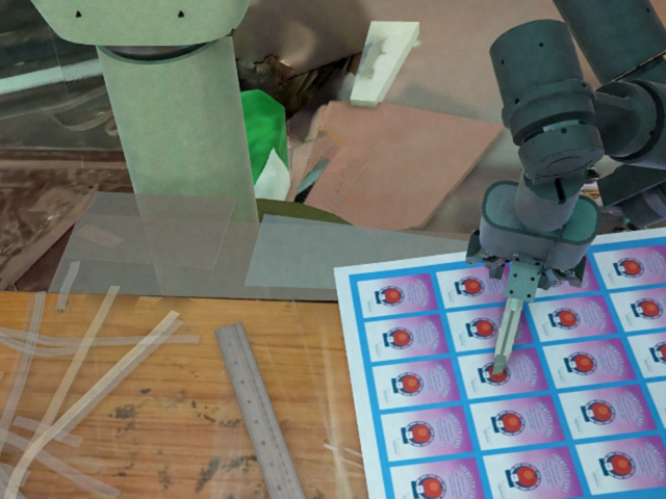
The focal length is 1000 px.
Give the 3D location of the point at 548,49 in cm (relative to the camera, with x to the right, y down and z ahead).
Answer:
(15.0, -14.0, 69.8)

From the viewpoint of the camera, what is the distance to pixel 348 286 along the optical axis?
106.6 centimetres

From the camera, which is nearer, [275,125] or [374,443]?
[374,443]

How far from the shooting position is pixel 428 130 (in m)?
2.437

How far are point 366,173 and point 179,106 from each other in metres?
1.235

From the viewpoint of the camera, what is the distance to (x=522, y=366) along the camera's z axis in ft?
3.216

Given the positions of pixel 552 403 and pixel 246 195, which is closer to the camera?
pixel 552 403

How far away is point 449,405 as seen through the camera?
95.2 cm

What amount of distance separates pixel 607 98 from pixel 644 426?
1.148 ft

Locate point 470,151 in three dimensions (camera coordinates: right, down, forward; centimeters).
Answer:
(32.7, -23.4, 237.4)

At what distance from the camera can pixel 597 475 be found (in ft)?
2.927

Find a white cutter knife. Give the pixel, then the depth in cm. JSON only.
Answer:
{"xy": [507, 326], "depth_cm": 100.2}

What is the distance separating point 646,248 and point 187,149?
53.2cm

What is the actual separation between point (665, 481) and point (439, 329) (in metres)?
0.259

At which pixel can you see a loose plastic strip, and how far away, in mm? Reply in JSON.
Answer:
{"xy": [66, 382], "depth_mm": 994}

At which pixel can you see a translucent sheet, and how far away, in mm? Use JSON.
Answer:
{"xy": [136, 228], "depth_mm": 1147}

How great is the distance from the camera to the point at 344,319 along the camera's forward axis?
3.392 ft

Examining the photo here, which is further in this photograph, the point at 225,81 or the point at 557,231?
the point at 225,81

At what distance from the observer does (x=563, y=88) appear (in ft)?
2.249

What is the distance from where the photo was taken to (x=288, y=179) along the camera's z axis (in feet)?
7.635

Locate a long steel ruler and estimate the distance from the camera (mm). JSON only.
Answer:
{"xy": [240, 357], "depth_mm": 1009}
